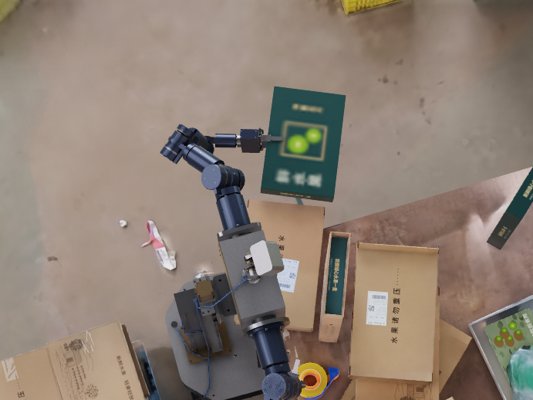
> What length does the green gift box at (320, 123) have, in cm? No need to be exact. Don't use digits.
Forty-five centimetres.
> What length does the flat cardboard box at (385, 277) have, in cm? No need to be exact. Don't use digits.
Fifty-three centimetres.
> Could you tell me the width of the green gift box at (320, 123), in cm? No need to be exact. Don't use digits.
Twenty-seven centimetres.
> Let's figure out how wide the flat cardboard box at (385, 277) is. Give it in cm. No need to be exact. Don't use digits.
Thirty-two centimetres.
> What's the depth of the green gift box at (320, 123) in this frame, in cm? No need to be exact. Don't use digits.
Four hundred eighty-eight centimetres.
